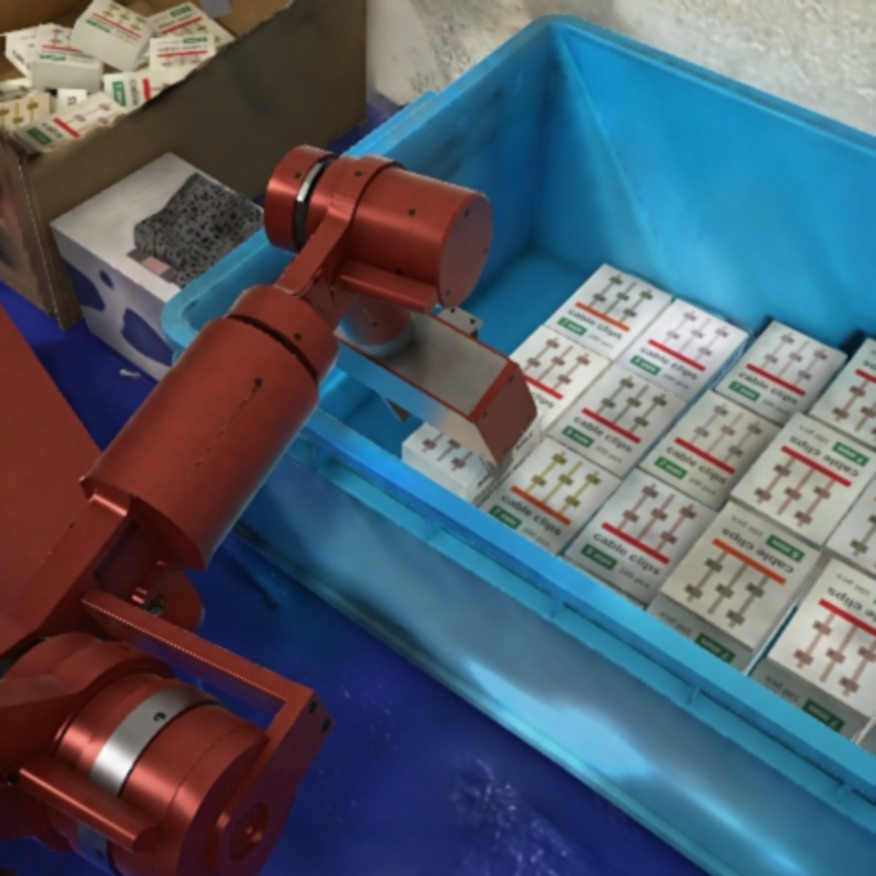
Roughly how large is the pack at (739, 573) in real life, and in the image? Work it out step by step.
True size ≈ 6.9 cm
Endpoints: (694, 544), (788, 605)
Size in the image = sqrt((788 - 694)^2 + (605 - 544)^2) = 112 px
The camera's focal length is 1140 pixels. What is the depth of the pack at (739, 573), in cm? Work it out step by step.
Distance = focal length * true size / size in the image = 1140 * 6.9 / 112 = 70.2 cm
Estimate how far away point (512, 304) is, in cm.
99.6
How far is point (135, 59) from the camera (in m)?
1.07
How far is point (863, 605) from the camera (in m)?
0.72
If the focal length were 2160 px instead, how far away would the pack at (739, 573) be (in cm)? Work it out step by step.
Distance = focal length * true size / size in the image = 2160 * 6.9 / 112 = 133.1 cm
